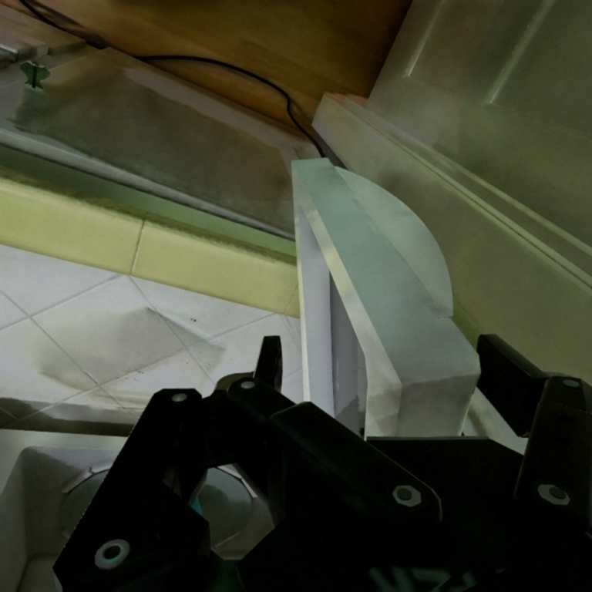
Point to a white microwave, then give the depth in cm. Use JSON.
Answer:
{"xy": [403, 342], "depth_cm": 13.8}

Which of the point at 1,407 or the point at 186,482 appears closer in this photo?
the point at 186,482

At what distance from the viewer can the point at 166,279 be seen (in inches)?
15.01

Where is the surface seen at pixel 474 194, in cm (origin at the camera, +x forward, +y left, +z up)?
(56.9, -25.1, 14.3)

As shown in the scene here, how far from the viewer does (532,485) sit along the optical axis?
0.073 m

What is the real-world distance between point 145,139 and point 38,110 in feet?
0.394

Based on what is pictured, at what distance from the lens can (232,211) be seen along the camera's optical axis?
1.535ft

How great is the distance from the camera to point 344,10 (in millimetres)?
1048

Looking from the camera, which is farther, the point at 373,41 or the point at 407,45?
the point at 373,41

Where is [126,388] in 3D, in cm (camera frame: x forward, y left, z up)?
(45.9, 19.3, -10.6)

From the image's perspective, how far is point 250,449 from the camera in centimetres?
11.5

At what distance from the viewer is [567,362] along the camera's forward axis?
1.082ft

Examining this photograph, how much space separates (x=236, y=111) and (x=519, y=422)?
97.8 centimetres

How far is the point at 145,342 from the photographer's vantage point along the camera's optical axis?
16.77 inches

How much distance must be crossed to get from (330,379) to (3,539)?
37.1cm

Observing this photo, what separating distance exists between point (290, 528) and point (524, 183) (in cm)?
62.5

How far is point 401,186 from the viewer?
2.088ft

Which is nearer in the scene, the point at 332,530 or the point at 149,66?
the point at 332,530

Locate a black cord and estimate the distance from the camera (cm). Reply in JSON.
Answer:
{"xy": [240, 69], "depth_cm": 108.0}
